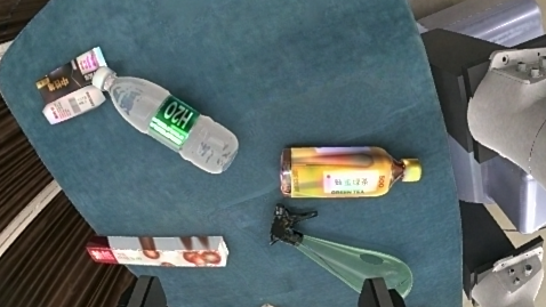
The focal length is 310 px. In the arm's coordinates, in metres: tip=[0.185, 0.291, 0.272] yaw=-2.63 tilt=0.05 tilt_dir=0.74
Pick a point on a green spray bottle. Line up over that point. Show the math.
Green spray bottle: at (342, 258)
Going straight down, the gripper lands at: (280, 83)
Offset right in the image: about 0.110 m
Offset up in the image: about -0.283 m
Image right, in the arm's axes = (cos(yaw), sin(yaw)) = (cos(-2.63), sin(-2.63)) = (-0.872, -0.490)
Image up, in the arm's axes = (-sin(yaw), cos(yaw)) = (0.490, -0.872)
Move = offset right * image right + offset up * image up = 0.110 * (-0.872, -0.490) + (-0.283) * (0.490, -0.872) = (-0.235, 0.193) m
Goal = tip + move = (0.185, 0.291) + (-0.235, 0.193) = (-0.050, 0.484) m
Length of the move = sqrt((-0.235)^2 + 0.193^2) = 0.304 m
Lined up before moving (within 0.02 m)? 0.304 >= 0.02, so no
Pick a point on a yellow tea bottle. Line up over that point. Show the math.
Yellow tea bottle: at (337, 175)
Going straight down, the gripper lands at: (280, 83)
Offset right in the image: about 0.079 m
Offset up in the image: about -0.106 m
Image right, in the arm's axes = (cos(yaw), sin(yaw)) = (cos(-2.63), sin(-2.63)) = (-0.872, -0.490)
Image up, in the arm's axes = (-sin(yaw), cos(yaw)) = (0.490, -0.872)
Move = offset right * image right + offset up * image up = 0.079 * (-0.872, -0.490) + (-0.106) * (0.490, -0.872) = (-0.121, 0.054) m
Goal = tip + move = (0.185, 0.291) + (-0.121, 0.054) = (0.064, 0.345) m
Length of the move = sqrt((-0.121)^2 + 0.054^2) = 0.133 m
Lined up before moving (within 0.02 m)? 0.133 >= 0.02, so no
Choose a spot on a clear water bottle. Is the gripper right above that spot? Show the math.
Clear water bottle: at (161, 111)
Going straight down, the gripper lands at: (280, 83)
Offset right in the image: about -0.150 m
Offset up in the image: about -0.020 m
Image right, in the arm's axes = (cos(yaw), sin(yaw)) = (cos(-2.63), sin(-2.63)) = (-0.872, -0.490)
Image up, in the arm's axes = (-sin(yaw), cos(yaw)) = (0.490, -0.872)
Move = offset right * image right + offset up * image up = -0.150 * (-0.872, -0.490) + (-0.020) * (0.490, -0.872) = (0.121, 0.091) m
Goal = tip + move = (0.185, 0.291) + (0.121, 0.091) = (0.306, 0.382) m
Length of the move = sqrt(0.121^2 + 0.091^2) = 0.151 m
Lined up (within 0.02 m)? 0.151 >= 0.02, so no
